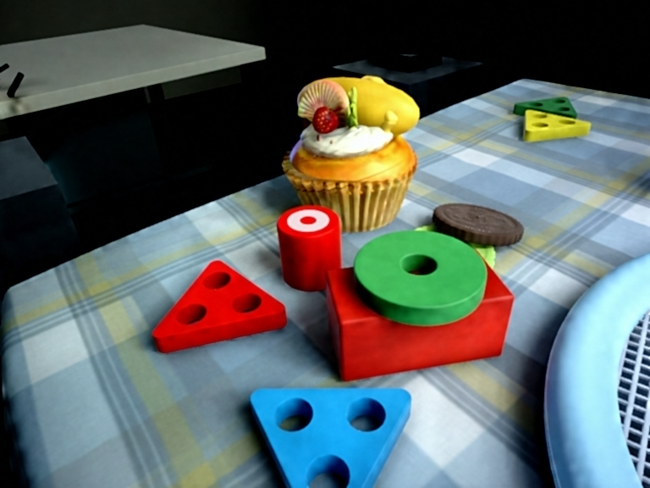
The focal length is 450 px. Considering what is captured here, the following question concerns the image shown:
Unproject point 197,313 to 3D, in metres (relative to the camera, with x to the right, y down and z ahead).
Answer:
(-0.052, 0.029, 0.185)

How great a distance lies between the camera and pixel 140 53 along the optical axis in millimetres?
854

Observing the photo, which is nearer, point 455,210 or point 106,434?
point 106,434

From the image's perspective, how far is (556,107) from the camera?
37.0cm

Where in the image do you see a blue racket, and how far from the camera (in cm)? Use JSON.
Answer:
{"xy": [575, 458], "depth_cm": 11.3}

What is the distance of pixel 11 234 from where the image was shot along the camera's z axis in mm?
315

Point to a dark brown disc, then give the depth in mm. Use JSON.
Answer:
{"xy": [476, 224], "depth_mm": 217}

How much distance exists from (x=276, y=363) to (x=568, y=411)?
9.5cm

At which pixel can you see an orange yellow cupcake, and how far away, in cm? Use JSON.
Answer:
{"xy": [346, 118], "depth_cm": 21.5}

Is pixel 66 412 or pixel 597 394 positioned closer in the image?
pixel 597 394

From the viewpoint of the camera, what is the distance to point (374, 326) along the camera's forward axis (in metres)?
0.14

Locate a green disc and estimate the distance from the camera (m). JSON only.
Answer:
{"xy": [449, 265], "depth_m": 0.150}

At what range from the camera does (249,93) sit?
2.904 ft

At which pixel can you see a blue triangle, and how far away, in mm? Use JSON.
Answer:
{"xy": [324, 451], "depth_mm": 126}

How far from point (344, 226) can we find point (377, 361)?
0.10 meters

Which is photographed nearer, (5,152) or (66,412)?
(66,412)

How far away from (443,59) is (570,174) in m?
0.37

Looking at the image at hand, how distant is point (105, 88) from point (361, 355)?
690 mm

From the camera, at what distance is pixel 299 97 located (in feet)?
0.79

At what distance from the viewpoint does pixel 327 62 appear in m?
1.43

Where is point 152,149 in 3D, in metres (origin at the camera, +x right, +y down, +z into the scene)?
(-0.340, -0.186, 0.887)

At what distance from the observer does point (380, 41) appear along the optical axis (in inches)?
48.19

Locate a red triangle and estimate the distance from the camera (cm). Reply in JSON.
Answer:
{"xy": [267, 315], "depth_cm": 17.5}
